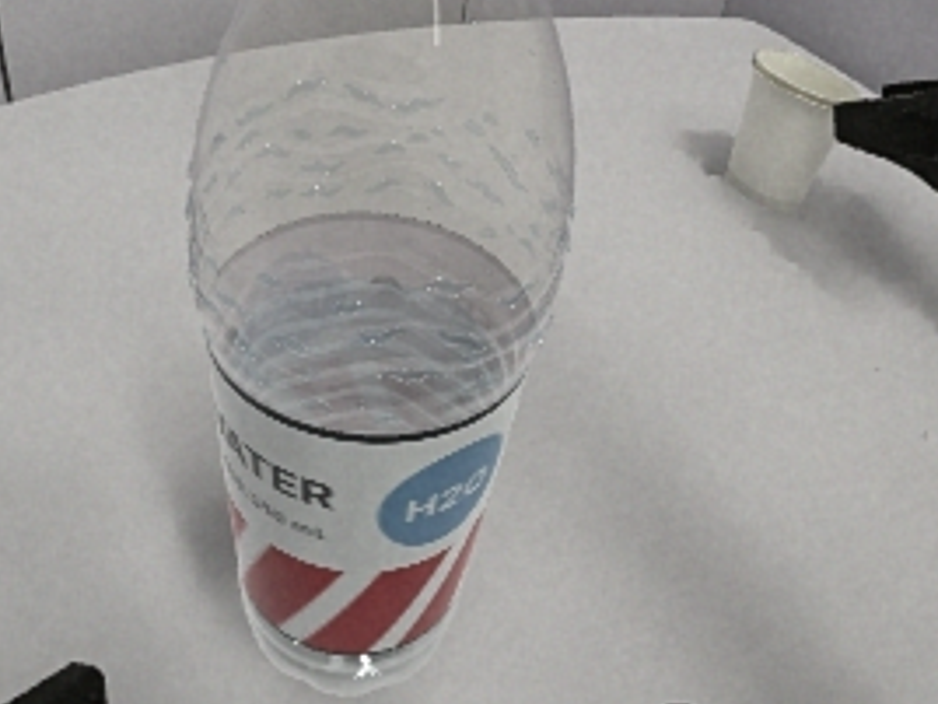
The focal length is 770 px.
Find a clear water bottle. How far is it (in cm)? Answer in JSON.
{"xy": [393, 278], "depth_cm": 9.9}
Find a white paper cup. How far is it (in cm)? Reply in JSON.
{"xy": [789, 99], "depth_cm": 38.3}
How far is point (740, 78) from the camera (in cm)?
59.6
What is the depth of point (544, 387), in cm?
31.5
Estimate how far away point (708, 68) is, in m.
0.600
